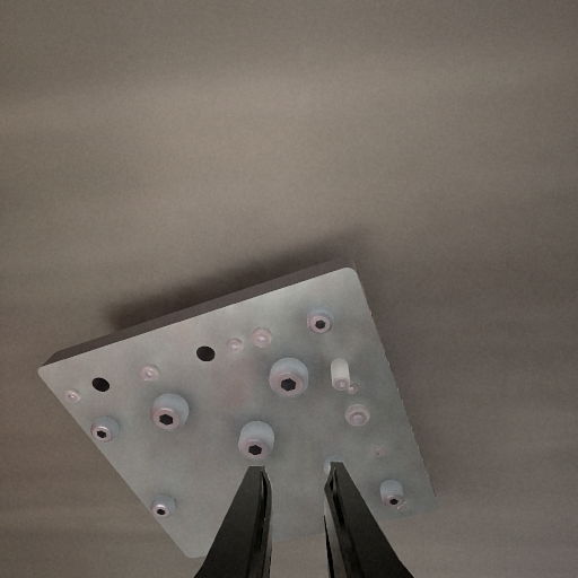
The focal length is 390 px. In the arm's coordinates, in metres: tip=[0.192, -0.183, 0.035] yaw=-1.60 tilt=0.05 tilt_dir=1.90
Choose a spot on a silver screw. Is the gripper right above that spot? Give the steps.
Silver screw: at (317, 316)
Spot straight below the gripper: (301, 398)
Gap right in the picture ≈ 0.004 m
Gap up in the picture ≈ 0.035 m
Picture right, in the arm's axes = (cos(yaw), sin(yaw)) = (cos(-1.60), sin(-1.60)) = (-0.029, -1.000)
Picture up, in the arm's axes = (-sin(yaw), cos(yaw)) = (1.000, -0.029)
Move = gap right · picture right + gap up · picture up = 0.004 · (-0.029, -1.000) + 0.035 · (1.000, -0.029) = (0.035, -0.005) m
New position = tip + move = (0.192, -0.183) + (0.035, -0.005) = (0.227, -0.188) m
Length of the move = √(0.035² + (-0.005)²) = 0.035 m
Lined up (within 0.02 m)? 0.035 ≥ 0.02, so no
